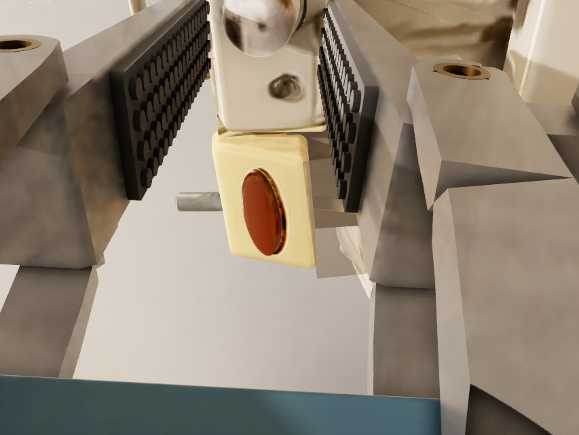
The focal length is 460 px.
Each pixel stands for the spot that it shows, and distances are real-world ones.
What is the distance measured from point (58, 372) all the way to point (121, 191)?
29mm

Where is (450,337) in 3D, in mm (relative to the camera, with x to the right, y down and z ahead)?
(7, 5, 20)

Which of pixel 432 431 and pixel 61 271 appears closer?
pixel 432 431

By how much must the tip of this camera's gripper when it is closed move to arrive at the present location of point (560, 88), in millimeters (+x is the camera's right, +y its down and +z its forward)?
(88, 10, 14)

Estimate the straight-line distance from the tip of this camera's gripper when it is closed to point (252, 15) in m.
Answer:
0.014

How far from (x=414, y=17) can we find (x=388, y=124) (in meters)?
0.119

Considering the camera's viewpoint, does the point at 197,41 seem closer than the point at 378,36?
No

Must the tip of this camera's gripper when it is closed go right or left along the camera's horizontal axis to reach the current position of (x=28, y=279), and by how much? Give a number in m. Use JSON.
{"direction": "left", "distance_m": 0.027}

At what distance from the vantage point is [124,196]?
0.069 metres

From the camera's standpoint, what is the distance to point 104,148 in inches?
2.36

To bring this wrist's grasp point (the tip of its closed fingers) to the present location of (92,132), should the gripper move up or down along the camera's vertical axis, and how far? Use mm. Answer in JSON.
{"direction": "down", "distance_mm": 38}

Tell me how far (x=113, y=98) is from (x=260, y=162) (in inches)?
4.52

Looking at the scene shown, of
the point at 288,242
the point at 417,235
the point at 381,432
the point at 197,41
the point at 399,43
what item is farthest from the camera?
the point at 288,242

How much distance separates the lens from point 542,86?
14.0 cm

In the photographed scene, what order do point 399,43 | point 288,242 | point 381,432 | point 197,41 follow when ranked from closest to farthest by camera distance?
point 381,432 → point 399,43 → point 197,41 → point 288,242

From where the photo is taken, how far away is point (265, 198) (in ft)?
0.591

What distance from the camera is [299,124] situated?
17.5cm

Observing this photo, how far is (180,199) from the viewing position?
23.7 cm

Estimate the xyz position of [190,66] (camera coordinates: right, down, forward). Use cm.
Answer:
(-2.3, -3.4, 10.4)

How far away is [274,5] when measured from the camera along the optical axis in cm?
11.1

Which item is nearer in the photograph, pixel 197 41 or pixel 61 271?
pixel 61 271

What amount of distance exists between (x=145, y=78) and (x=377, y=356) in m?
0.050

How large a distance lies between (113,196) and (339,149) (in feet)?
0.117

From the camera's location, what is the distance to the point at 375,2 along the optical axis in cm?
15.2

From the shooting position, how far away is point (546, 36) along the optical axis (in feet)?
0.434

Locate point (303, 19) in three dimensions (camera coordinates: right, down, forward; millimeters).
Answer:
(5, -64, 148)

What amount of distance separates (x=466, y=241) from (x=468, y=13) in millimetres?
157
